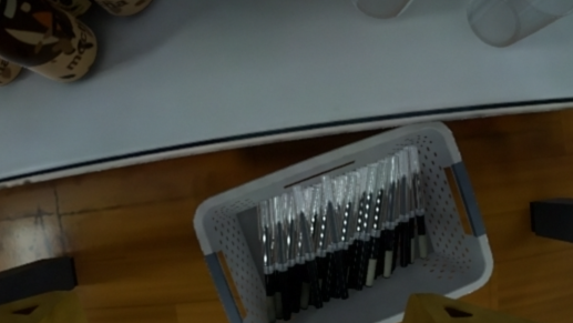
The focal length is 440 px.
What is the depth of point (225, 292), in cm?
39.0
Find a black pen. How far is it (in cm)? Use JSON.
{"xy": [390, 182], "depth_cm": 45.3}
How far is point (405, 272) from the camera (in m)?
0.471
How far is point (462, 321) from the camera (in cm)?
7.1
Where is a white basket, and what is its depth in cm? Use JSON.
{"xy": [347, 319], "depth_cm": 41.3}
